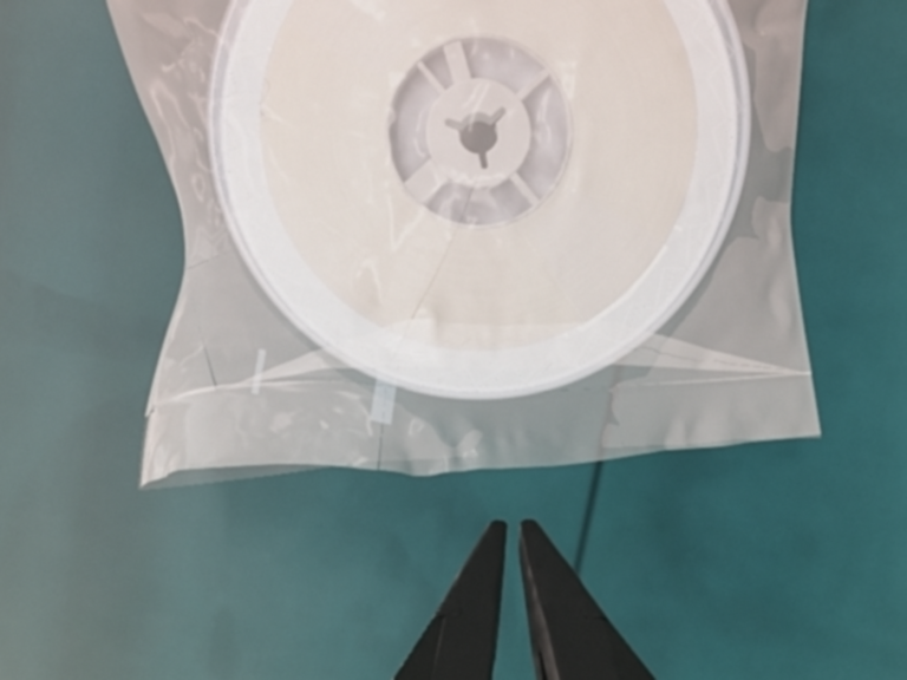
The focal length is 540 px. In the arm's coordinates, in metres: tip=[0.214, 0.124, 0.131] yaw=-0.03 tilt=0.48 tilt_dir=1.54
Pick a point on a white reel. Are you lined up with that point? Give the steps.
White reel: pixel (223, 79)
Where the gripper would land: (498, 435)
Gap right in the image ~ -0.090 m
Gap up in the image ~ 0.123 m
Image right, in the arm's axes = (cos(yaw), sin(yaw)) = (cos(-0.03), sin(-0.03)) = (1.000, -0.030)
Image up, in the arm's axes = (-sin(yaw), cos(yaw)) = (0.030, 1.000)
Move = gap right * image right + gap up * image up = -0.090 * (1.000, -0.030) + 0.123 * (0.030, 1.000) = (-0.086, 0.126) m
Target = tip + move = (0.214, 0.124) + (-0.086, 0.126) = (0.128, 0.250) m
Distance to move = sqrt((-0.086)**2 + 0.126**2) = 0.153 m
Lined up (within 0.02 m)? 0.153 >= 0.02, so no
